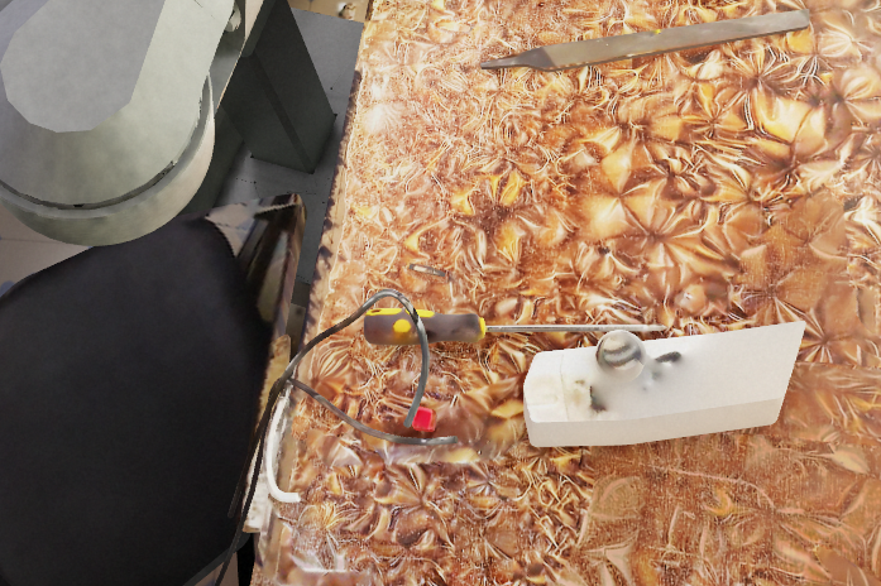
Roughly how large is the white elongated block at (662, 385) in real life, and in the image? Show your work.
Actual size ≈ 20.0 cm
Edge pixels: (523, 392), (789, 379)
Size in the image = sqrt((789 - 523)^2 + (392 - 379)^2) = 266 px
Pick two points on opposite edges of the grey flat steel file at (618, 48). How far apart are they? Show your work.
Actual size ≈ 29.5 cm
Edge pixels: (481, 68), (808, 21)
Size in the image = sqrt((808 - 481)^2 + (68 - 21)^2) = 330 px
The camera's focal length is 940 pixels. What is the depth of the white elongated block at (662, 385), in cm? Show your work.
Distance = focal length * actual size / size in the image = 940 * 20.0 / 266 = 70.7 cm
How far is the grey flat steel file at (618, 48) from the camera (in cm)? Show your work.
Distance = focal length * actual size / size in the image = 940 * 29.5 / 330 = 84.0 cm
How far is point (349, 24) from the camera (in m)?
1.720
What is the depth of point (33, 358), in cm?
124.8
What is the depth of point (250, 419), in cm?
118.8
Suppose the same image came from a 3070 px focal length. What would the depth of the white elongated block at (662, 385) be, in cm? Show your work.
Distance = focal length * actual size / size in the image = 3070 * 20.0 / 266 = 230.8 cm
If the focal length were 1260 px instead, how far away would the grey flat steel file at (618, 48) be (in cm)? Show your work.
Distance = focal length * actual size / size in the image = 1260 * 29.5 / 330 = 112.6 cm
